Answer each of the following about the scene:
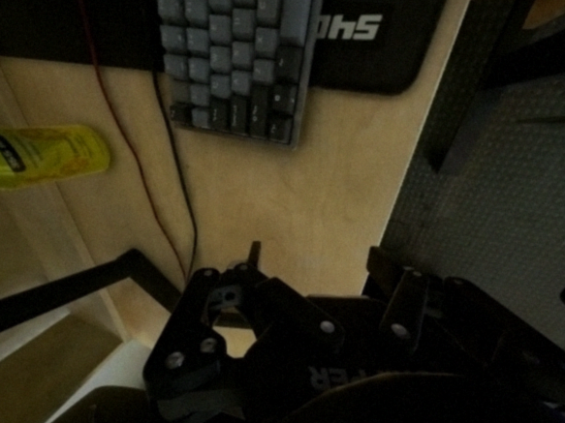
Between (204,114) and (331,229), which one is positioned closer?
(204,114)

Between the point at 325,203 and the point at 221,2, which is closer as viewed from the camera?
the point at 221,2

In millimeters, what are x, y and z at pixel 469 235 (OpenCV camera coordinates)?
(813, 109, 884)

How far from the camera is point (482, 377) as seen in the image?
0.202 feet

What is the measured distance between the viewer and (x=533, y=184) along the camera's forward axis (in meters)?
0.754

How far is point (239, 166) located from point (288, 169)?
0.061m

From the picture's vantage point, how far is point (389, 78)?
0.165 m

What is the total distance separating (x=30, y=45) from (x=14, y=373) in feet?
2.568

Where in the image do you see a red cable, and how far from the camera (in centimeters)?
(115, 118), 26.0 centimeters

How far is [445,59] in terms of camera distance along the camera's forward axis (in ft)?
0.503

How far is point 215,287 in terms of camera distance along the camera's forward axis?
9.9 centimetres

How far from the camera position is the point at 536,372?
0.063 metres

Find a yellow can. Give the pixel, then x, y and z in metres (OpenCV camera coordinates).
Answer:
(36,163), at (-0.281, -0.055, 0.222)

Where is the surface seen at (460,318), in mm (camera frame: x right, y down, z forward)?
(100, 61, 112)

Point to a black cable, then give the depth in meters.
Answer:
(161, 104), 0.235 meters

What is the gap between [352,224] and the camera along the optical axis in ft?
0.739

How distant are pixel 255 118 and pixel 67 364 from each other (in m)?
0.837

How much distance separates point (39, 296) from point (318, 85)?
1.445ft

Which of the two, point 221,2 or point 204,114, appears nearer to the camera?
point 221,2

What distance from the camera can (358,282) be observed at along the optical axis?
254 mm
